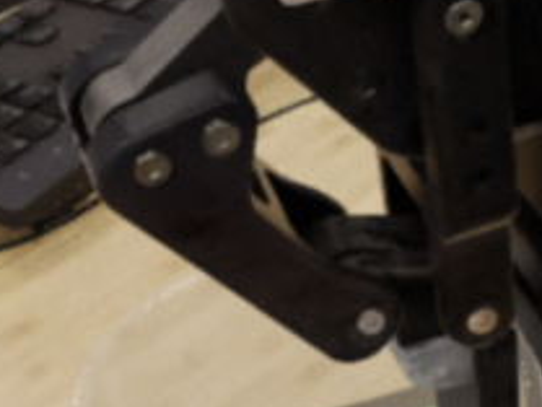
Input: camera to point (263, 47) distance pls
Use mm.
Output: 217 millimeters or so.
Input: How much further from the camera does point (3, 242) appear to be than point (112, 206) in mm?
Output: Just about 438 millimeters.
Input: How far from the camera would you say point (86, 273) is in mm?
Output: Maybe 635 millimeters.
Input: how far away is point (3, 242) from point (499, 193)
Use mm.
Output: Close to 446 millimeters.
